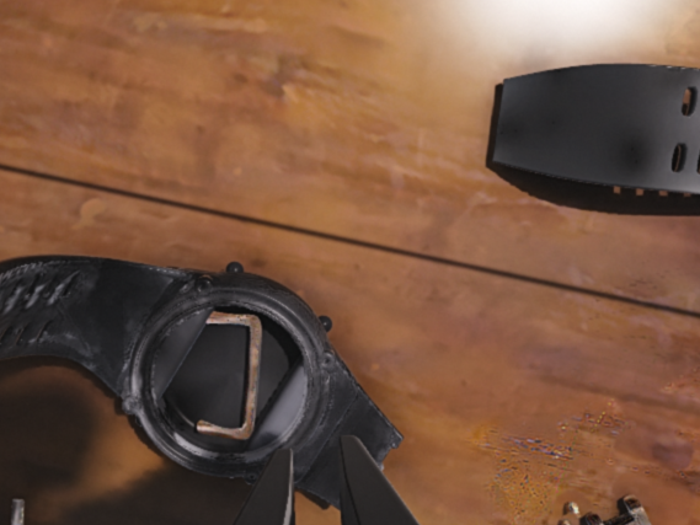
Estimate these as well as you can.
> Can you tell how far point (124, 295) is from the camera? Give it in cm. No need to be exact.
13 cm.
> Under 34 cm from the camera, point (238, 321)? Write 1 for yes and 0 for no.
1
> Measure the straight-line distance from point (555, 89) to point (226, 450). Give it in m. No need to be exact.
0.11 m.
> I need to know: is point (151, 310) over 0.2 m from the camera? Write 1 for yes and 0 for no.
0
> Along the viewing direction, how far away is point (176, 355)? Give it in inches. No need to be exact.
5 in.
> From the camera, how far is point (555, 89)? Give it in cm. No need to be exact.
14 cm.
